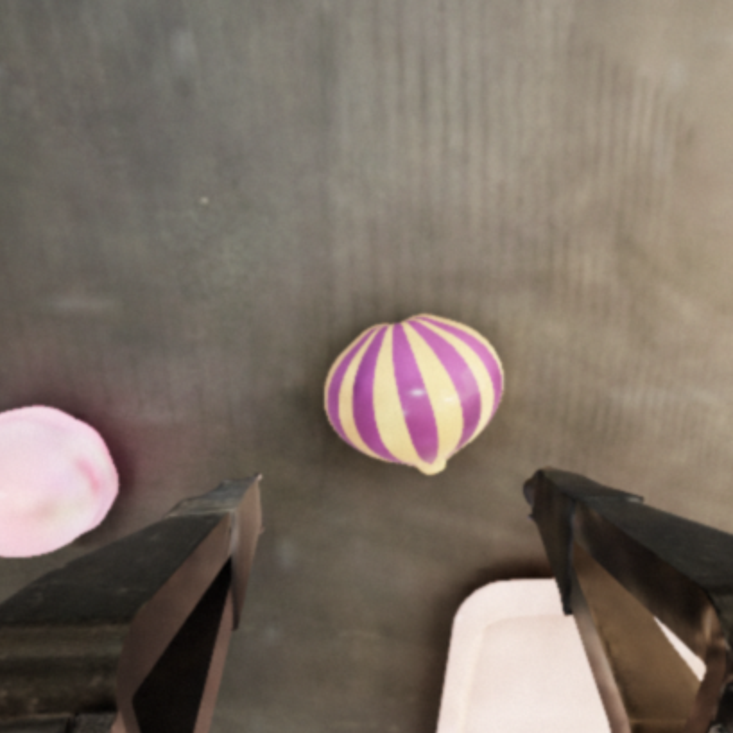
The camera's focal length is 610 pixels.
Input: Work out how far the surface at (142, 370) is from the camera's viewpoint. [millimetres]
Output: 196 mm.
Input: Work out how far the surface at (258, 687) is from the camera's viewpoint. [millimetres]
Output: 219 mm.
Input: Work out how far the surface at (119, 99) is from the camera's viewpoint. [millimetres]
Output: 181 mm.
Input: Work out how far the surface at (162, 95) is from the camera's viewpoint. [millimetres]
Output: 181 mm.
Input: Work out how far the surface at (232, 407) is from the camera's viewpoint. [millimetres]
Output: 198 mm.
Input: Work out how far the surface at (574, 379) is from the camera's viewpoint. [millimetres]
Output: 195 mm.
